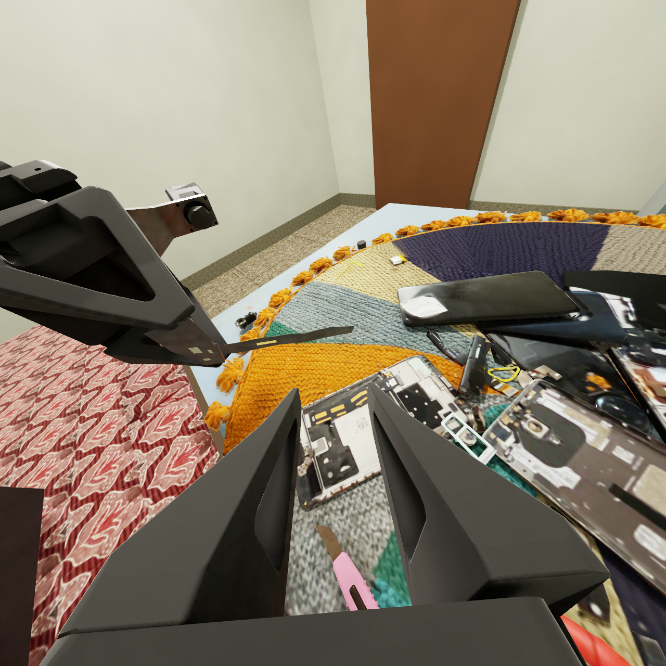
Operator: Need to know how much deeper the surface at [336, 285] is than the white sim tray at [487, 454].
A) 16.9 cm
B) 11.6 cm
Robot: A
Operator: Need to know how much deeper the black glossy phone at [442, 297] is than the surface at [242, 438].
A) 2.5 cm
B) 8.4 cm
C) 4.6 cm
D) 15.3 cm
Robot: C
Operator: Need to know how much deeper the surface at [411, 374] is than the surface at [249, 444].
A) 18.0 cm
B) 12.3 cm
C) 8.3 cm
D) 5.7 cm
Robot: B
Operator: Need to know how much deeper the surface at [511, 336] is than the surface at [605, 599].
A) 13.6 cm
B) 6.5 cm
C) 9.4 cm
Robot: C
Operator: the depth at the surface at [150, 285]?
A) 9.2 cm
B) 14.7 cm
C) 3.6 cm
D) 5.7 cm
Robot: A
